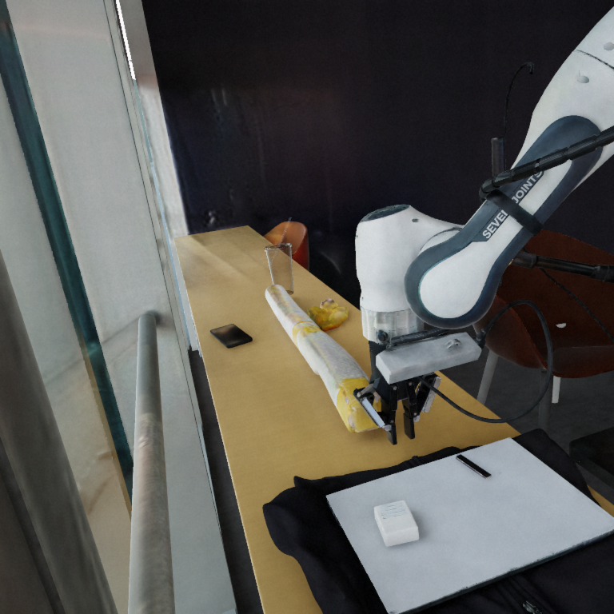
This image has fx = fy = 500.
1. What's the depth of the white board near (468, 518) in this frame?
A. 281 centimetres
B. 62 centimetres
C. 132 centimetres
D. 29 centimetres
B
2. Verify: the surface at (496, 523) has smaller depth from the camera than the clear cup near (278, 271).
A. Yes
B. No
A
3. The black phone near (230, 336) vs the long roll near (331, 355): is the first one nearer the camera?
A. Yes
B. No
B
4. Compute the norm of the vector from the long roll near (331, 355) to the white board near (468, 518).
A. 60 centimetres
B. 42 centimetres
B
